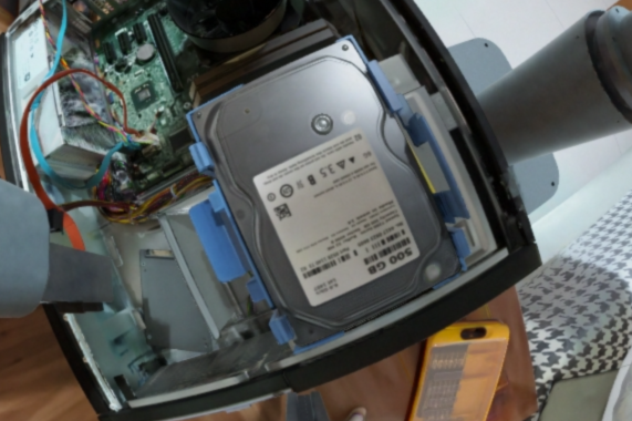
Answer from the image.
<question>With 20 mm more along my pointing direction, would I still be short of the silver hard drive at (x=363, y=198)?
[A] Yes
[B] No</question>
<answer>A</answer>
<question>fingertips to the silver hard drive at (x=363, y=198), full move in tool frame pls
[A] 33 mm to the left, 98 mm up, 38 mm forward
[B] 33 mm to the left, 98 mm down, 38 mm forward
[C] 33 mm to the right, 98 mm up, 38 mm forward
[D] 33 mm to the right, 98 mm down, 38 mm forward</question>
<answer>C</answer>
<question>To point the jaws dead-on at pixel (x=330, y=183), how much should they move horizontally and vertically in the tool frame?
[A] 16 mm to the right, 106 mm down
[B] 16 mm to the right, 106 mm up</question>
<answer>B</answer>
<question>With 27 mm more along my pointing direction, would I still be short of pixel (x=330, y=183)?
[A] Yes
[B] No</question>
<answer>A</answer>
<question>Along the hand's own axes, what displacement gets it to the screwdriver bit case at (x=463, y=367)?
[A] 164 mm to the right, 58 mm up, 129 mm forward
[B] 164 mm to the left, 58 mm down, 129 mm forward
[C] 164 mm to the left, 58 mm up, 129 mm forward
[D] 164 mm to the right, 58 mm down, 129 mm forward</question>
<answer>D</answer>
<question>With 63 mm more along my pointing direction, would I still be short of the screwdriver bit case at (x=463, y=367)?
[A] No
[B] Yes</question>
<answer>B</answer>
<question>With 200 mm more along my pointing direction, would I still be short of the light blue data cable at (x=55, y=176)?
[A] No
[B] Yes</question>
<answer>A</answer>
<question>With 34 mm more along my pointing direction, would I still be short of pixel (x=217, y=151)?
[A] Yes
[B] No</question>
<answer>A</answer>
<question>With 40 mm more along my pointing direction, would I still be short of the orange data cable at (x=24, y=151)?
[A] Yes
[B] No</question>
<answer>B</answer>
